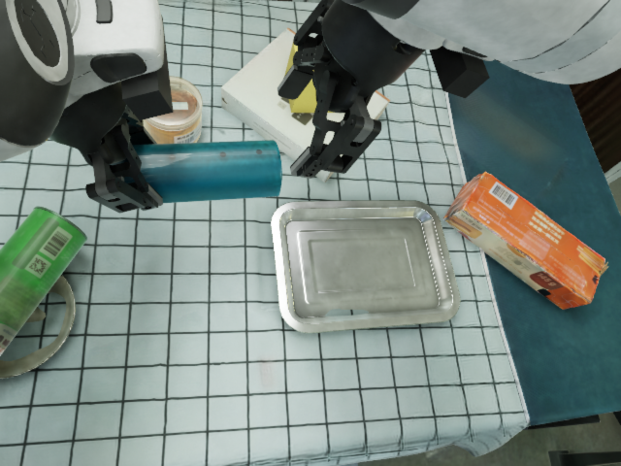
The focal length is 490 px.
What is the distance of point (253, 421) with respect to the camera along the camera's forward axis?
56.6 cm

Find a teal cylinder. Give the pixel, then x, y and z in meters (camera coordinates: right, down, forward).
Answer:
(208, 164), at (-0.100, -0.067, 0.480)

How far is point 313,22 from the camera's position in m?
0.43

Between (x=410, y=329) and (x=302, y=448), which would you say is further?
(x=410, y=329)

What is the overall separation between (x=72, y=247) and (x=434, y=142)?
556 mm

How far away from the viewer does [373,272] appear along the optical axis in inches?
26.87

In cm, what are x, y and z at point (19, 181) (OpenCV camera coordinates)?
(-37.1, -6.6, 62.6)

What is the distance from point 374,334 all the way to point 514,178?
1.251 ft

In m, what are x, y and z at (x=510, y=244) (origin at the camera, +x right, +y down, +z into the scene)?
(0.283, 0.016, 0.692)

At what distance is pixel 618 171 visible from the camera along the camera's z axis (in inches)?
56.82

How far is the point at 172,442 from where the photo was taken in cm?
54.0

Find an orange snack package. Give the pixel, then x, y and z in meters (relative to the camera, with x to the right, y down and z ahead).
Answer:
[577, 280], at (0.378, 0.067, 0.694)

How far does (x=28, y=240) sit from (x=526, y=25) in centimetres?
51.0

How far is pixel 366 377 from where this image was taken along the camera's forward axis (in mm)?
620

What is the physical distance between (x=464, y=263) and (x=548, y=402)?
21.7 cm

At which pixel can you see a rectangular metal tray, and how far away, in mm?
(396, 298), 674 mm

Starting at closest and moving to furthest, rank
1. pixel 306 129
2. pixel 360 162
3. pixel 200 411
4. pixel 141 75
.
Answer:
pixel 141 75 < pixel 200 411 < pixel 306 129 < pixel 360 162

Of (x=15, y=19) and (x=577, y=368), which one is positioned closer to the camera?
(x=15, y=19)

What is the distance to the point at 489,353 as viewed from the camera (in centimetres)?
67.4

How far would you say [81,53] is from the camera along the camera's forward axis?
297 millimetres
